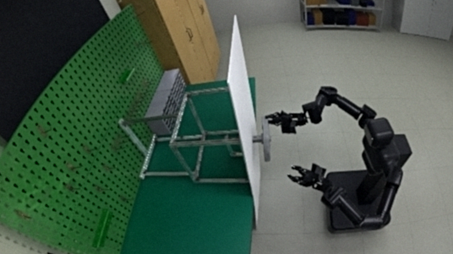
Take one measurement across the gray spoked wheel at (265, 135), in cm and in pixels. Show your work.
Real size ≈ 28.1 cm
Endpoints: (264, 115), (267, 162)
Apparent size = √((267 − 264)² + (162 − 115)²) = 47 px
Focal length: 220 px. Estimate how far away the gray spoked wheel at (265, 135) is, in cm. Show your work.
Distance from the camera = focal length × real size / apparent size = 220 × 28.1 / 47 = 131.5 cm
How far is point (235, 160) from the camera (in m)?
1.546
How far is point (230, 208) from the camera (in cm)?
135.2
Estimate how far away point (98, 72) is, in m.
1.244
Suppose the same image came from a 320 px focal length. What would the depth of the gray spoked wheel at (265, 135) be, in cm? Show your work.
Distance from the camera = focal length × real size / apparent size = 320 × 28.1 / 47 = 191.3 cm
